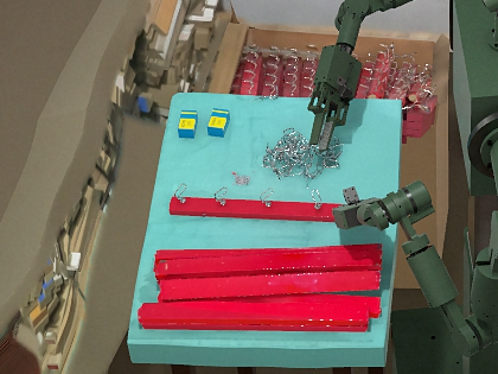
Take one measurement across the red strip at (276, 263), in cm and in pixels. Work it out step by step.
Real size ≈ 47.2 cm
Edges: (155, 269), (381, 259)
Size in pixels = √((381 − 155)² + (269 − 259)²) = 226 px
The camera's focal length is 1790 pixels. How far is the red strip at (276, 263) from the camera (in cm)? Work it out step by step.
Distance = focal length × real size / size in pixels = 1790 × 47.2 / 226 = 373.8 cm
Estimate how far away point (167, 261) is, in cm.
374.6
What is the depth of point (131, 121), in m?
4.60
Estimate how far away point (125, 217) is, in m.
4.39
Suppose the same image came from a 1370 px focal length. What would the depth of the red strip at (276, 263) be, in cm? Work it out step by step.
Distance = focal length × real size / size in pixels = 1370 × 47.2 / 226 = 286.1 cm
